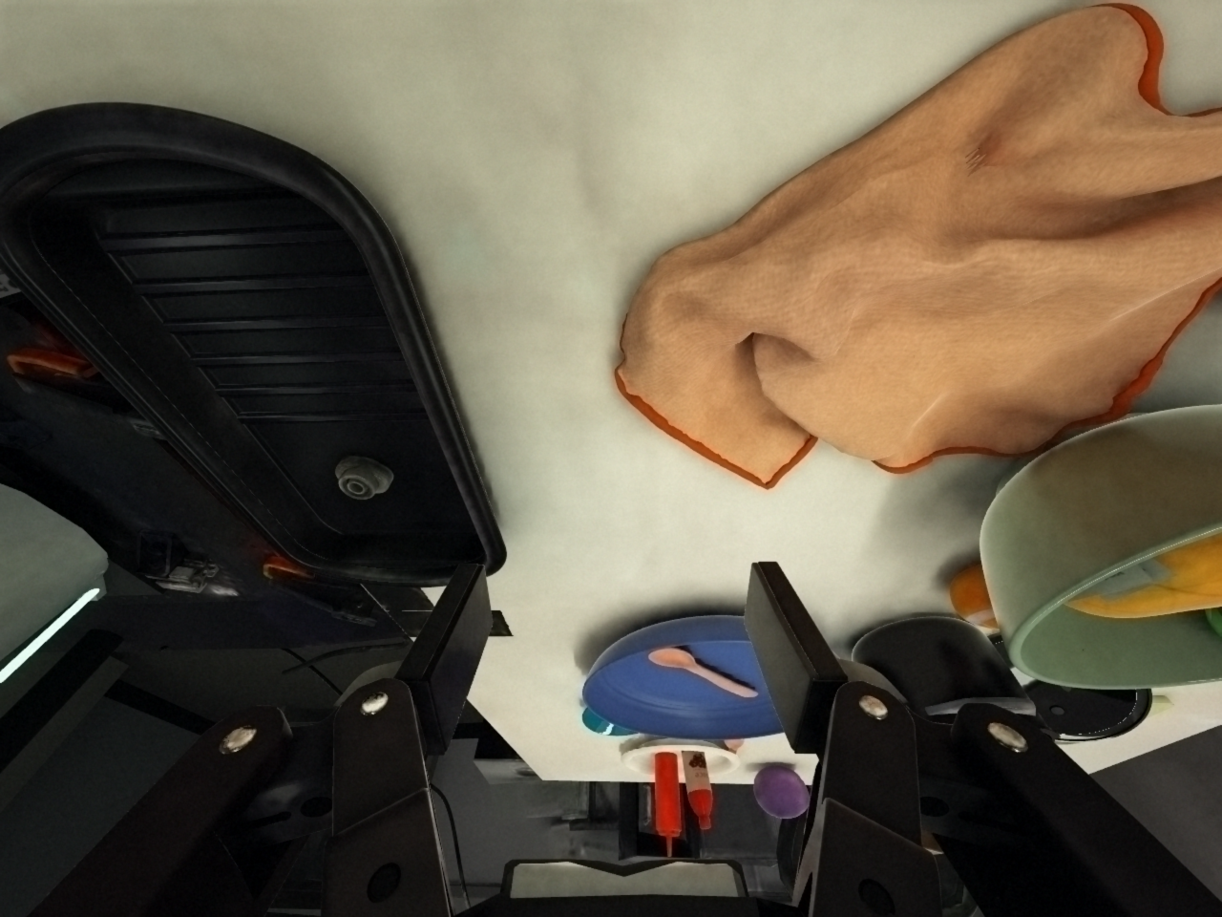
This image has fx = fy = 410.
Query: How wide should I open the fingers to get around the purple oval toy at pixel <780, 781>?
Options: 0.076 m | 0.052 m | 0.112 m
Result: 0.076 m
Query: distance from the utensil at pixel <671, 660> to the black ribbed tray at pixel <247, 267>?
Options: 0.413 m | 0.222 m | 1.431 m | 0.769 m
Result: 0.413 m
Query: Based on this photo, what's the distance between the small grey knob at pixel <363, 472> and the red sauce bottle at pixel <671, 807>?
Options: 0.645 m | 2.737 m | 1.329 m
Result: 0.645 m
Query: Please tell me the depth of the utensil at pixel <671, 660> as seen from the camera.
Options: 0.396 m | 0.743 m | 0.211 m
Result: 0.396 m
